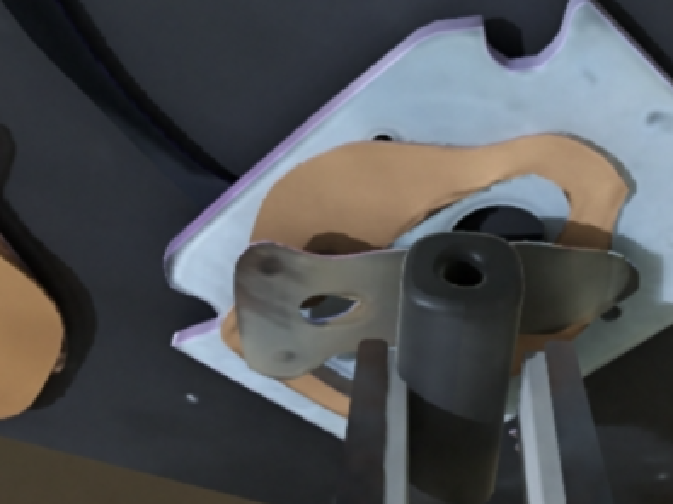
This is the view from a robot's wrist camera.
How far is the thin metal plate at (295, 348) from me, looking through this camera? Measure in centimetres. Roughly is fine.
16 cm
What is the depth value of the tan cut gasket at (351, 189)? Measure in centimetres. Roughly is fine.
14 cm
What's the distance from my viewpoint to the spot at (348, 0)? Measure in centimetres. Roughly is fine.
13 cm
